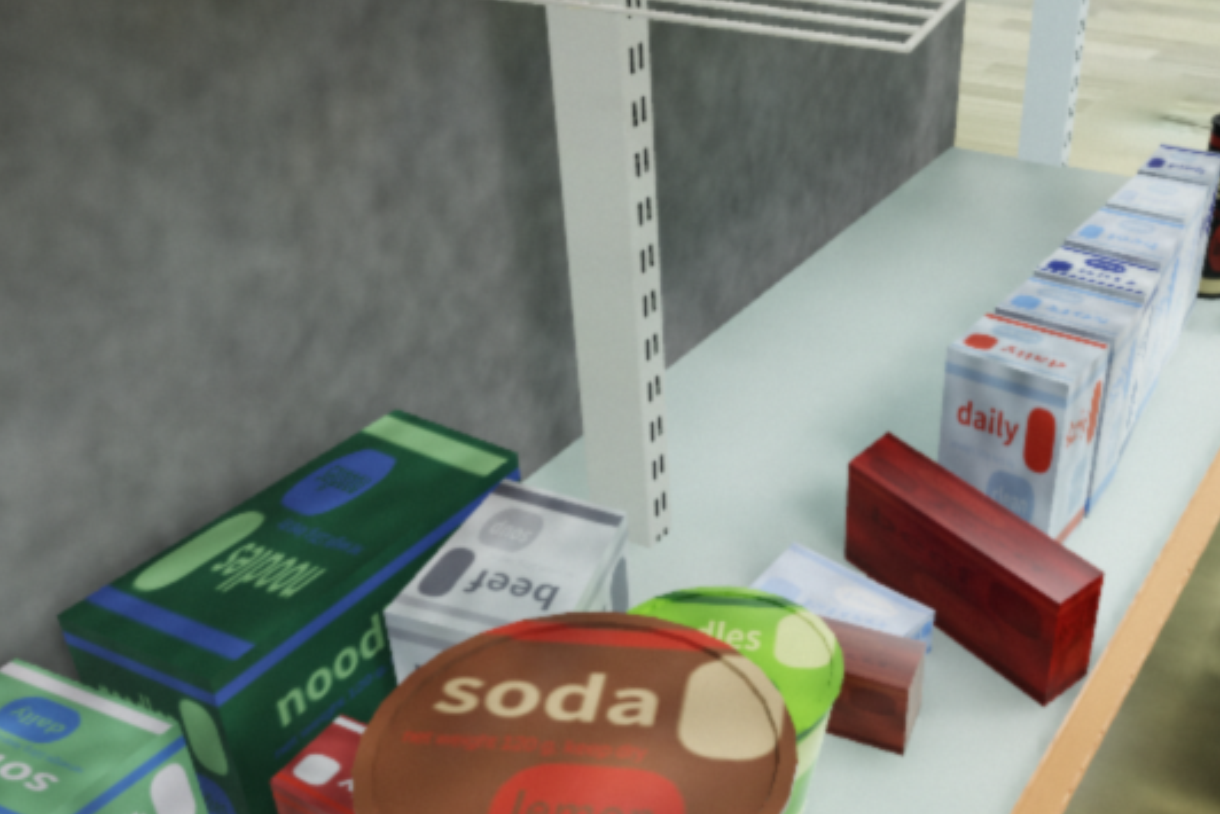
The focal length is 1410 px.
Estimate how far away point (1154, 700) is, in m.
1.136
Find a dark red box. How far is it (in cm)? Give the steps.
Location: (950, 562)
Endpoints: (848, 472), (1091, 653)
Size in pixels = sqrt((1091 - 848)^2 + (653 - 472)^2) = 303 px
Actual size: about 21.1 cm
Distance from the camera = focal length * actual size / size in pixels = 1410 * 21.1 / 303 = 98.2 cm
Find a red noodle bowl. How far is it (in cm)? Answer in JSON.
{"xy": [640, 762], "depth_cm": 45.3}
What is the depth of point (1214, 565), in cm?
128.2
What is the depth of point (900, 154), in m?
1.630
